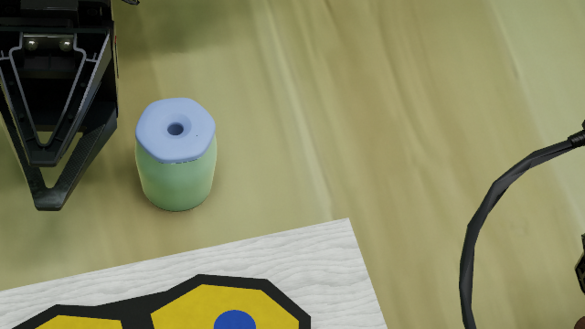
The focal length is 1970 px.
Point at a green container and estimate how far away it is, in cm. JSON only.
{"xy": [159, 178], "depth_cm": 115.2}
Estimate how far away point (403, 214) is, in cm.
118.7
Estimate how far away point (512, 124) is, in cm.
122.9
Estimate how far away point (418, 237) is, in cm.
117.8
